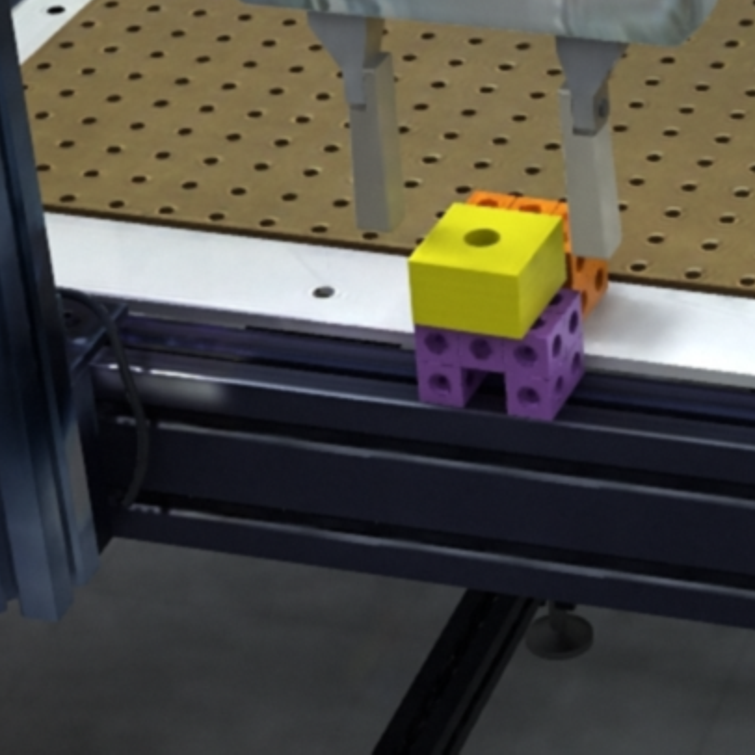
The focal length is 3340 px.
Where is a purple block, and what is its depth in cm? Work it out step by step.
Pixel: (458, 363)
Edge pixels: (416, 365), (583, 352)
Size in pixels = sqrt((583 - 416)^2 + (365 - 352)^2) = 168 px
Actual size ≈ 7.1 cm
Depth = focal length * actual size / size in pixels = 3340 * 7.1 / 168 = 141.2 cm
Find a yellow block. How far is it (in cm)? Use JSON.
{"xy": [478, 259], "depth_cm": 135.6}
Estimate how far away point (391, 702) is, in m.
2.868
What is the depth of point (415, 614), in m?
2.980
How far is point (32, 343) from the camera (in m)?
1.396
